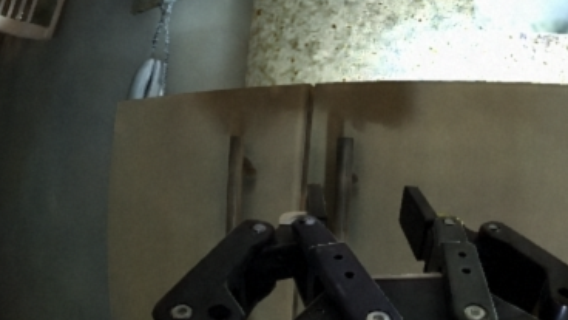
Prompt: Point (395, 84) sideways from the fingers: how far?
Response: 4.3 cm right

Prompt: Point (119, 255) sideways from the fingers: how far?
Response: 26.2 cm left

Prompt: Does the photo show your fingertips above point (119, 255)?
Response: Yes

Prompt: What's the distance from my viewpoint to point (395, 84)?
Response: 26.0 cm

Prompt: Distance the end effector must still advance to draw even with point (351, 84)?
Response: 11.9 cm

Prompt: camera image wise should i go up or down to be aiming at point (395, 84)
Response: Up

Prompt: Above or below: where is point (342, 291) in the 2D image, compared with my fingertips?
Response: Below

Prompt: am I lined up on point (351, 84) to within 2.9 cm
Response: No

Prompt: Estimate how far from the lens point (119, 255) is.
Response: 35.6 cm

